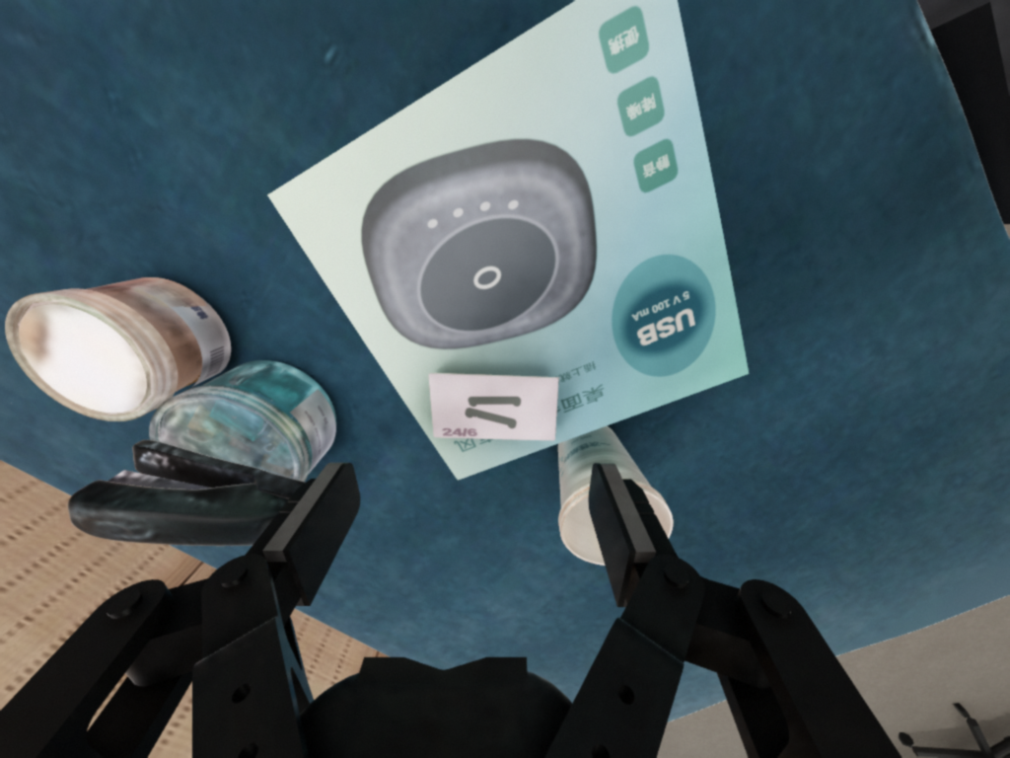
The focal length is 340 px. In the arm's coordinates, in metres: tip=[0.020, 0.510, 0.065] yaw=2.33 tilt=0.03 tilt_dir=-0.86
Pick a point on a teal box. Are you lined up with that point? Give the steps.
Teal box: pixel (573, 206)
Spot straight below the gripper: (482, 424)
Error right in the image ≈ 0.037 m
Error up in the image ≈ 0.092 m
Image right, in the arm's axes = (cos(yaw), sin(yaw)) = (cos(2.33), sin(2.33)) = (-0.688, 0.725)
Image up, in the arm's axes = (-sin(yaw), cos(yaw)) = (-0.725, -0.688)
Move = error right × image right + error up × image up = 0.037 × (-0.688, 0.725) + 0.092 × (-0.725, -0.688) = (-0.092, -0.036) m
Goal = tip + move = (0.020, 0.510) + (-0.092, -0.036) = (-0.072, 0.474) m
Length of the move = √((-0.092)² + (-0.036)²) = 0.099 m
Lined up (within 0.02 m)? 0.099 ≥ 0.02, so no
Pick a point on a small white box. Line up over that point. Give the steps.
Small white box: pixel (479, 405)
Spot straight below the gripper: (482, 424)
Error right in the image ≈ -0.001 m
Error up in the image ≈ 0.009 m
Image right, in the arm's axes = (cos(yaw), sin(yaw)) = (cos(2.33), sin(2.33)) = (-0.688, 0.725)
Image up, in the arm's axes = (-sin(yaw), cos(yaw)) = (-0.725, -0.688)
Move = error right × image right + error up × image up = -0.001 × (-0.688, 0.725) + 0.009 × (-0.725, -0.688) = (-0.006, -0.007) m
Goal = tip + move = (0.020, 0.510) + (-0.006, -0.007) = (0.014, 0.503) m
Length of the move = √((-0.006)² + (-0.007)²) = 0.009 m
Lined up to begin with (within 0.02 m)? 0.009 < 0.02, so yes
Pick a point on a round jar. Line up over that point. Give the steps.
Round jar: pixel (185, 333)
Spot straight below the gripper: (482, 424)
Error right in the image ≈ -0.208 m
Error up in the image ≈ 0.017 m
Image right, in the arm's axes = (cos(yaw), sin(yaw)) = (cos(2.33), sin(2.33)) = (-0.688, 0.725)
Image up, in the arm's axes = (-sin(yaw), cos(yaw)) = (-0.725, -0.688)
Move = error right × image right + error up × image up = -0.208 × (-0.688, 0.725) + 0.017 × (-0.725, -0.688) = (0.131, -0.162) m
Goal = tip + move = (0.020, 0.510) + (0.131, -0.162) = (0.151, 0.348) m
Length of the move = √(0.131² + (-0.162)²) = 0.208 m
Lined up to begin with (within 0.02 m)? 0.208 ≥ 0.02, so no
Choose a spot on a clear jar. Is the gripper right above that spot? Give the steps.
Clear jar: pixel (322, 433)
Spot straight below the gripper: (482, 424)
Error right in the image ≈ -0.134 m
Error up in the image ≈ -0.063 m
Image right, in the arm's axes = (cos(yaw), sin(yaw)) = (cos(2.33), sin(2.33)) = (-0.688, 0.725)
Image up, in the arm's axes = (-sin(yaw), cos(yaw)) = (-0.725, -0.688)
Move = error right × image right + error up × image up = -0.134 × (-0.688, 0.725) + (-0.063) × (-0.725, -0.688) = (0.138, -0.054) m
Goal = tip + move = (0.020, 0.510) + (0.138, -0.054) = (0.158, 0.456) m
Length of the move = √(0.138² + (-0.054)²) = 0.148 m
Lined up (within 0.02 m)? 0.148 ≥ 0.02, so no
